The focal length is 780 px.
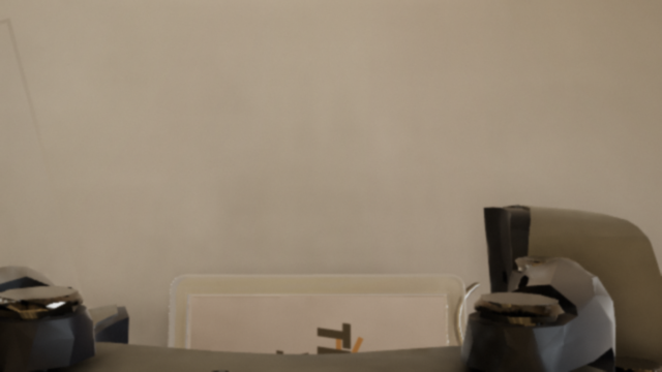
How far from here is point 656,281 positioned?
102mm

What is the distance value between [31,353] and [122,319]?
6.7cm

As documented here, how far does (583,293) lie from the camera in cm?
7.4

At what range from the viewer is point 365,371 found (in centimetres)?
6.8

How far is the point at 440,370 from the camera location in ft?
0.22

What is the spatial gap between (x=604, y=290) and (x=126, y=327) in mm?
81

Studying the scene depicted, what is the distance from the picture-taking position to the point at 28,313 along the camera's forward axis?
6.5 cm

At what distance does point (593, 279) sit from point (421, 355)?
0.071ft

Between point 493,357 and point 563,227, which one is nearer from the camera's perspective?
point 493,357

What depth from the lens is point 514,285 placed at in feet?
0.32

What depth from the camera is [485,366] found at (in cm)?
6.5

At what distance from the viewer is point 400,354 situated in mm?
74

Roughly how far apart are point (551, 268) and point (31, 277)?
0.06m

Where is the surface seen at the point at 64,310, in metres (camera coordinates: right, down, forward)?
(-0.023, 0.011, 0.067)

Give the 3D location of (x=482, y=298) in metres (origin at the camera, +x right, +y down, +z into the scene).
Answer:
(0.013, 0.010, 0.068)

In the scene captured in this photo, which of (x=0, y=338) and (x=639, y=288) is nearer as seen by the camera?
(x=0, y=338)
